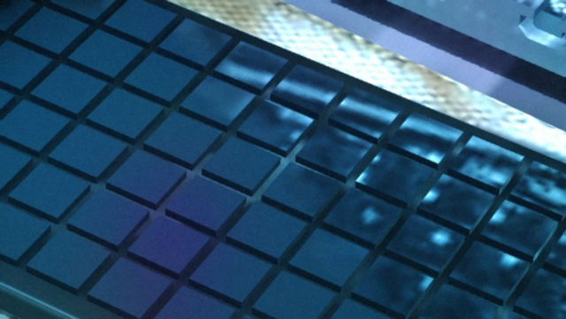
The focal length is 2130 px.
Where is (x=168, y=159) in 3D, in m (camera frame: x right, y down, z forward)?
(-0.032, 0.000, 0.590)

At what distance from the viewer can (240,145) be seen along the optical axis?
0.593 m

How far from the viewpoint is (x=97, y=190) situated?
58.0cm

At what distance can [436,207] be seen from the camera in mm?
579

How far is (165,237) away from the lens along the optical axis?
564 millimetres

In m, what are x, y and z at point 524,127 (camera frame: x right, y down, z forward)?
(0.071, -0.009, 0.627)

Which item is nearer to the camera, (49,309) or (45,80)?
(49,309)

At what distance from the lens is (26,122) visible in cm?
59.5

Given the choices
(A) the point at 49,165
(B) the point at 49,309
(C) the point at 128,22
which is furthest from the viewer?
(C) the point at 128,22

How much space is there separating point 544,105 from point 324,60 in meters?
0.073

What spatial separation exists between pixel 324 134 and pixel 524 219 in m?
0.062

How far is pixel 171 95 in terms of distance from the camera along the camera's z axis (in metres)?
0.607

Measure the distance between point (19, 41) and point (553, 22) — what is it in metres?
0.163

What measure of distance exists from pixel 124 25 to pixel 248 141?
0.060 m

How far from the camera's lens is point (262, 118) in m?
0.602

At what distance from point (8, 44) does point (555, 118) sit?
17.1 cm

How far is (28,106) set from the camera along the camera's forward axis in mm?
600

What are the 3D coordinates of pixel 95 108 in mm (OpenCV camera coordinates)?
(-53, -14, 605)

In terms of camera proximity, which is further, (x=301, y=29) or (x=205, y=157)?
(x=301, y=29)

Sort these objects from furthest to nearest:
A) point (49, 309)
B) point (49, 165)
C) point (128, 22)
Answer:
point (128, 22), point (49, 165), point (49, 309)

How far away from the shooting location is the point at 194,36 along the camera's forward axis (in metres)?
0.627

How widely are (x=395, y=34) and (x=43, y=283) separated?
181 millimetres

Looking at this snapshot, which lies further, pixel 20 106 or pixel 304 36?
pixel 304 36
